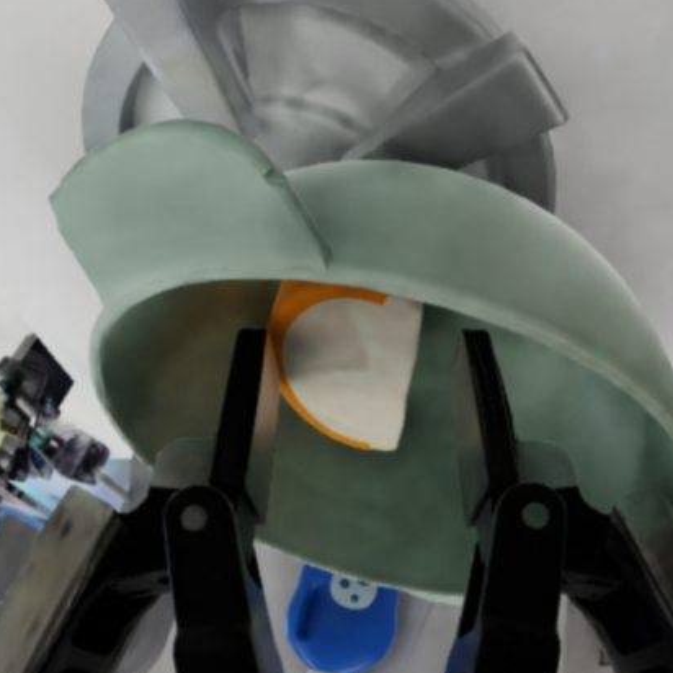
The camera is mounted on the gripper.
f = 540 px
In the actual world, the surface at x=216, y=574 is how far from the surface at x=405, y=237 in mm?
Answer:
57
quick q: the surface at x=209, y=454 under 200 millimeters from the cam? Return a boolean.
Answer:
true
What depth does the camera see the surface at x=216, y=574 at in mm?
Answer:
76
Does the surface at x=399, y=126 lie farther from the camera than the surface at x=564, y=234? Return a boolean.
Answer:
true
Checking: how far is the surface at x=399, y=126 from the surface at x=338, y=667 in mm?
Answer:
309
Estimate the camera's range to the surface at x=405, y=237. Report lengths in mm.
Answer:
59
How far is the surface at x=338, y=667 from me, looking through this camera in mm?
Answer:
287
